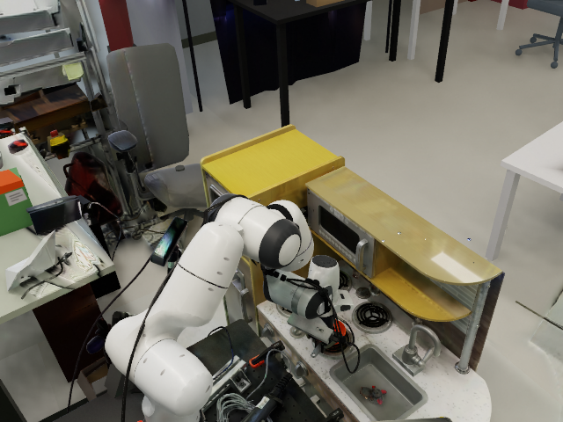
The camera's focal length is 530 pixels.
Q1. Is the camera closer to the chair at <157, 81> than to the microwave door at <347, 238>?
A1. No.

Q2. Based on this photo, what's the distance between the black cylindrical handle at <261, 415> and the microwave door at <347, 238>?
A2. 0.58 meters.

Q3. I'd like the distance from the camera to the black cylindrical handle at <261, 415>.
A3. 1.32 meters.

